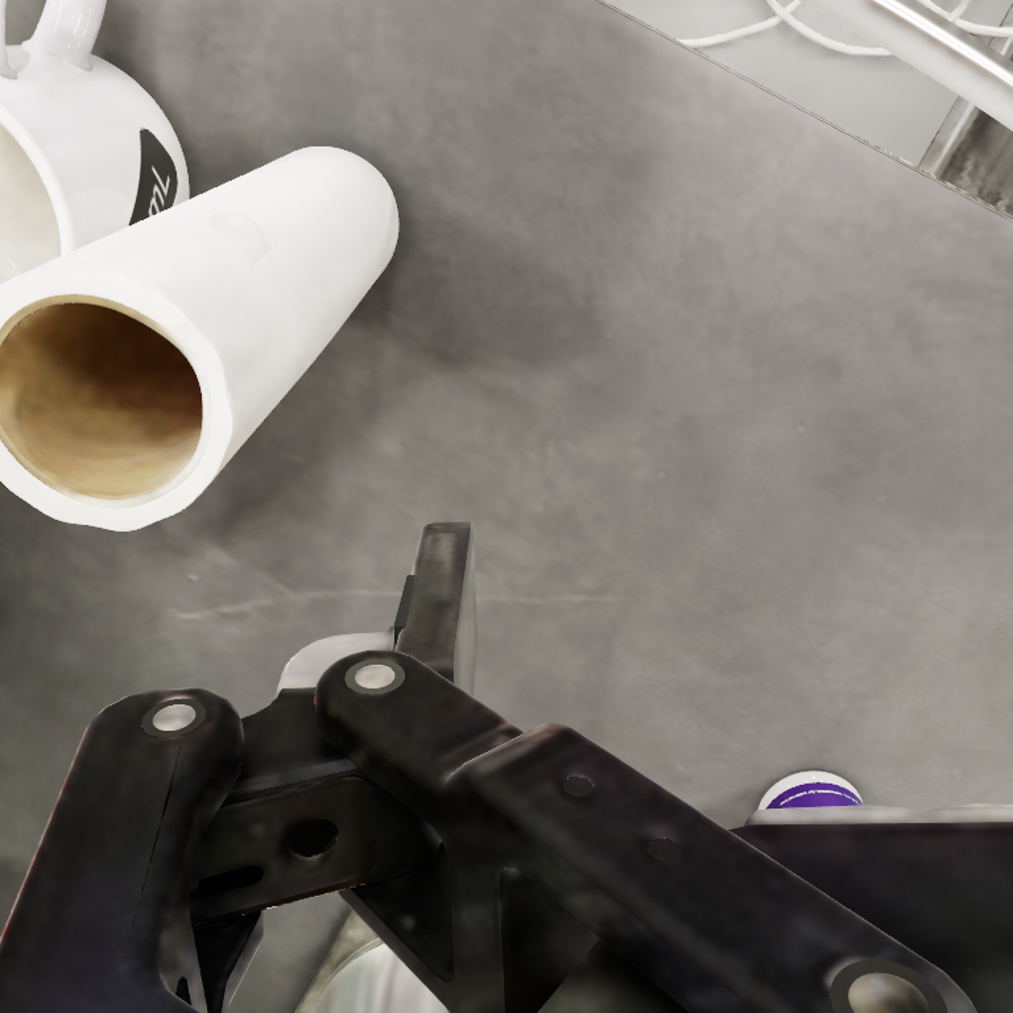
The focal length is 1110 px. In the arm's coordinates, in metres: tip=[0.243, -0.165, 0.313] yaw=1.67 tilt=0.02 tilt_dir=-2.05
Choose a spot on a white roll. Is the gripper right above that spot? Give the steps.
White roll: pixel (123, 380)
Spot straight below the gripper: (639, 237)
Gap right in the picture ≈ -0.131 m
Gap up in the picture ≈ -0.005 m
Picture right, in the arm's axes = (cos(yaw), sin(yaw)) = (cos(1.67), sin(1.67)) = (-0.099, 0.995)
Picture up, in the arm's axes = (-sin(yaw), cos(yaw)) = (-0.995, -0.099)
Move = gap right × picture right + gap up × picture up = -0.131 × (-0.099, 0.995) + (-0.005) × (-0.995, -0.099) = (0.018, -0.130) m
New position = tip + move = (0.243, -0.165) + (0.018, -0.130) = (0.261, -0.295) m
Distance to move = √(0.018² + (-0.130)²) = 0.131 m
Lined up (within 0.02 m)? 0.131 ≥ 0.02, so no
